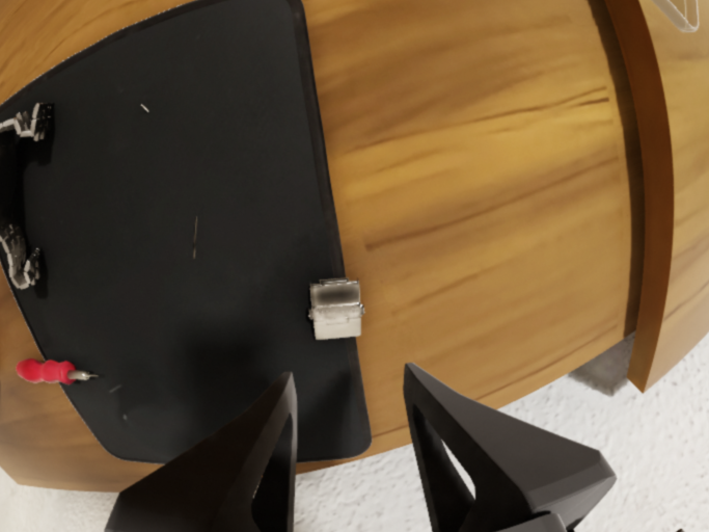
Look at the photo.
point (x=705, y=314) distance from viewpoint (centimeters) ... 17
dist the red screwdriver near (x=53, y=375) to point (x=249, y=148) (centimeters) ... 19
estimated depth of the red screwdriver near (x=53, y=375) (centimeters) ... 14
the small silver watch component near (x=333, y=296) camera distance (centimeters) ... 15
